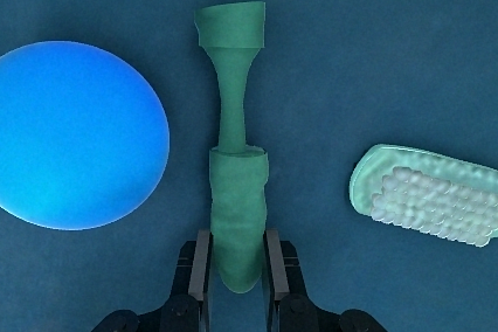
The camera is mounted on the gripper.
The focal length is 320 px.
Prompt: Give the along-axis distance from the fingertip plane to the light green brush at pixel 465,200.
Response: 0.006 metres.

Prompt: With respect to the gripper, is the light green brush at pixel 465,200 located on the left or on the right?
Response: Right.

